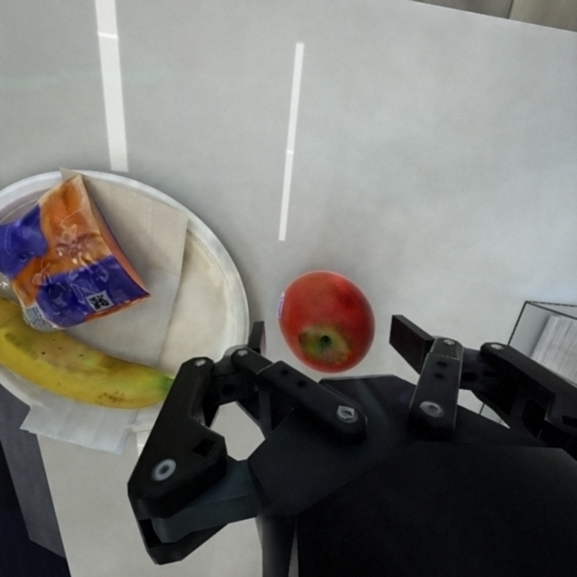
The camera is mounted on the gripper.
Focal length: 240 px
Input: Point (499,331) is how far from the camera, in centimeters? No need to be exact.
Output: 24 centimeters
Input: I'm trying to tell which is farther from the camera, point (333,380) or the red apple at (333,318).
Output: the red apple at (333,318)
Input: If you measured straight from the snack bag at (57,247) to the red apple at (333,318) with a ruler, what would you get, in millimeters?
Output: 182 millimeters
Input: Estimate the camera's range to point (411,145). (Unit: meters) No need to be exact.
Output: 0.19 meters
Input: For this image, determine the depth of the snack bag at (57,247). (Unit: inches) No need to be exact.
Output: 6 inches
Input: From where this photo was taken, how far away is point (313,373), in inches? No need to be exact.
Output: 10 inches
